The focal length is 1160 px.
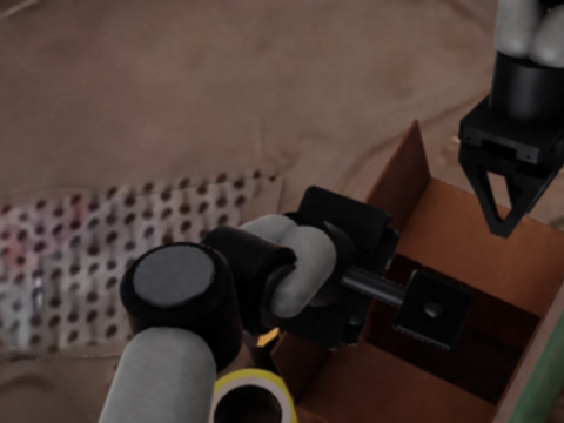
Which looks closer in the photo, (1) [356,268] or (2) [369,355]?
(1) [356,268]

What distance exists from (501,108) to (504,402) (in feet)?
0.71

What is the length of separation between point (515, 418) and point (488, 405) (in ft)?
0.12

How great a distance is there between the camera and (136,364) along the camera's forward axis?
1.990 feet

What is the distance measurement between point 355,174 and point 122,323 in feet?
1.07

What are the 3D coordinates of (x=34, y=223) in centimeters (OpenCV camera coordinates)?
(-30.0, 1.5, 139.9)

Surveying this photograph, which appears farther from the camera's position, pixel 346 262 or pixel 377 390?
pixel 377 390

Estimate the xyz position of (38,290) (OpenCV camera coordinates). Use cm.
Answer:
(-28.4, 9.3, 134.5)

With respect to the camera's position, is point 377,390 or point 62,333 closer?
point 377,390

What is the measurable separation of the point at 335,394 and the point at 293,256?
284 millimetres

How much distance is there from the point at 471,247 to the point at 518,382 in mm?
169

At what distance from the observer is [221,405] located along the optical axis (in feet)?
3.92

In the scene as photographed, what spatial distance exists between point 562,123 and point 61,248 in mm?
721

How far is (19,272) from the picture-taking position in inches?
53.56

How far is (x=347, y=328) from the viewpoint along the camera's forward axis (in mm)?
815

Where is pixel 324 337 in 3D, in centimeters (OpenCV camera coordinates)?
(2.9, 8.6, 78.9)

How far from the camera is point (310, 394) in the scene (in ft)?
3.16

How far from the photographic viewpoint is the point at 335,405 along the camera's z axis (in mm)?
954

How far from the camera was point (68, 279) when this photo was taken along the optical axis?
1.35m

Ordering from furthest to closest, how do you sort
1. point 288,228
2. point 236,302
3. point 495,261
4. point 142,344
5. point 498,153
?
point 495,261 → point 498,153 → point 288,228 → point 236,302 → point 142,344

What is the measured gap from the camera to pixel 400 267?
1.09 m

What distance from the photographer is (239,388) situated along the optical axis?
47.04 inches

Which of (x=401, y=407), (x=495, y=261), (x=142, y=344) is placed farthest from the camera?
(x=495, y=261)
